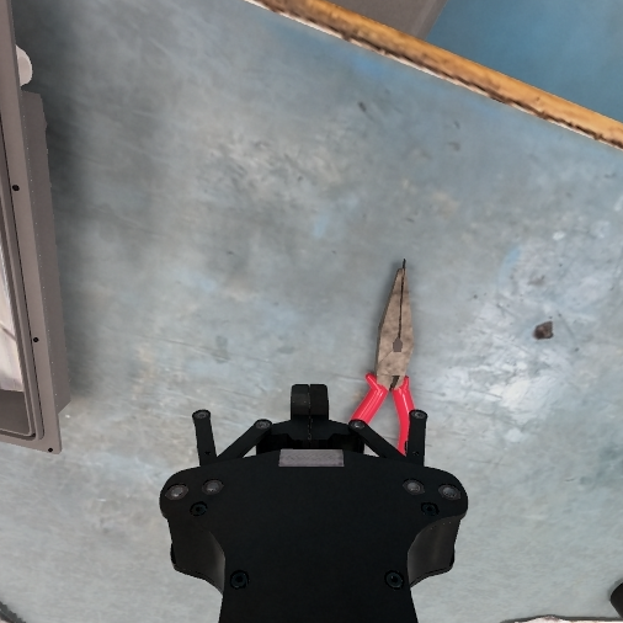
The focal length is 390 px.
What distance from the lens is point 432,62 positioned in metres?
0.20

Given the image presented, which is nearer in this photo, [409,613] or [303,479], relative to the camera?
[409,613]

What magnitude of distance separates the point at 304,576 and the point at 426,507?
0.04 meters

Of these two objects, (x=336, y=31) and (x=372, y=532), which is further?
(x=336, y=31)

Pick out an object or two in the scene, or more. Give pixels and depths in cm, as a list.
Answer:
- red handled pliers (394, 355): 25.0 cm

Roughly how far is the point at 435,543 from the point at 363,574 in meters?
0.03

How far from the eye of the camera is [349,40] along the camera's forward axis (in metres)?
0.20

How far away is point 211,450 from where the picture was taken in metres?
0.13

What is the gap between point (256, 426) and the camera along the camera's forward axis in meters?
0.14

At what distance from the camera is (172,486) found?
113 mm

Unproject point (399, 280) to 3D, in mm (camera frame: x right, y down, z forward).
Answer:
(51, -16, 235)

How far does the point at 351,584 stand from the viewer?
0.283 ft

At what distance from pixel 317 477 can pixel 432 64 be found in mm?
198

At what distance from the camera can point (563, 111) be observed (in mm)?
215

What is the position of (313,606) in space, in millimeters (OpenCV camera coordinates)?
(0, 65, 81)

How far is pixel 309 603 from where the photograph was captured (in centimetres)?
8.2

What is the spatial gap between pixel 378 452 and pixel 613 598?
0.44 metres

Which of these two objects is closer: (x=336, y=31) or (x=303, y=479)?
(x=303, y=479)
